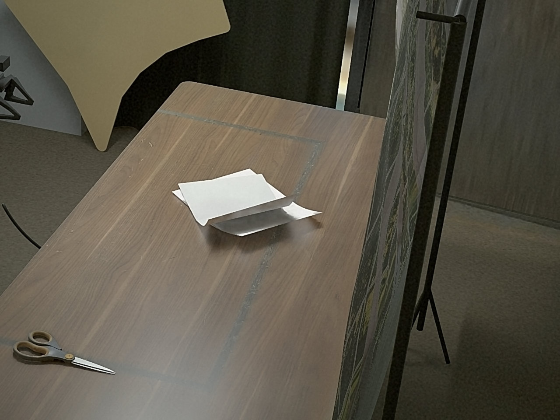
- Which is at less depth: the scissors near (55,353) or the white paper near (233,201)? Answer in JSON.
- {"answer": "scissors"}
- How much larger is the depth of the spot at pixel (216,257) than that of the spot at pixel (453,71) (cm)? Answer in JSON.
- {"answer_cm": 90}
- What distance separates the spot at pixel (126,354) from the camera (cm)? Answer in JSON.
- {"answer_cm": 204}
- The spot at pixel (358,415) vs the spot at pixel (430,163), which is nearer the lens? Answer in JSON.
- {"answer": "spot at pixel (430,163)"}
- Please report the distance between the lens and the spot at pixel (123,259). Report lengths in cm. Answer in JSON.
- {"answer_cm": 231}
